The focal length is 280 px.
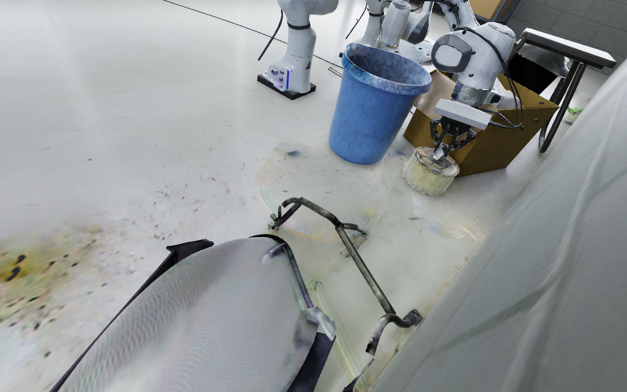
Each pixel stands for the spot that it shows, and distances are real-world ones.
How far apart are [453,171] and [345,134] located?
0.364 m

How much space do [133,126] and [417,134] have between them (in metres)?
0.985

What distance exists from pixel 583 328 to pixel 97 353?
437mm

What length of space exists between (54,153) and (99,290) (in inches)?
17.30

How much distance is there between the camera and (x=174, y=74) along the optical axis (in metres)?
1.126

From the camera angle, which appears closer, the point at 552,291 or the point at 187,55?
the point at 552,291

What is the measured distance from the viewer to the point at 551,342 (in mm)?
142

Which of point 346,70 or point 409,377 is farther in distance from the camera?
point 346,70

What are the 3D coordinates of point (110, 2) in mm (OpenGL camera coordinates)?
(-1124, 1074, -1545)

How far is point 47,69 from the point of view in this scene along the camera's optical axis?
3.165 ft

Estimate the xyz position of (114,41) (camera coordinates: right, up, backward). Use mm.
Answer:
(-867, 672, -1217)

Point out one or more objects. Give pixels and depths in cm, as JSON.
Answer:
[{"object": "round tin", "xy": [428, 187], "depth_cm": 89.2}, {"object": "blue bucket", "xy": [399, 84], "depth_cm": 73.9}]

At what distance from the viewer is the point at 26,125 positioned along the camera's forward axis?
75.9 cm

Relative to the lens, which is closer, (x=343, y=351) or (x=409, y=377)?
(x=409, y=377)

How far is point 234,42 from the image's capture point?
1.507 meters

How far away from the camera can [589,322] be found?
13.0cm

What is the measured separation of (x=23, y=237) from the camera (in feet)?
1.792

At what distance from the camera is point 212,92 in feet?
3.561
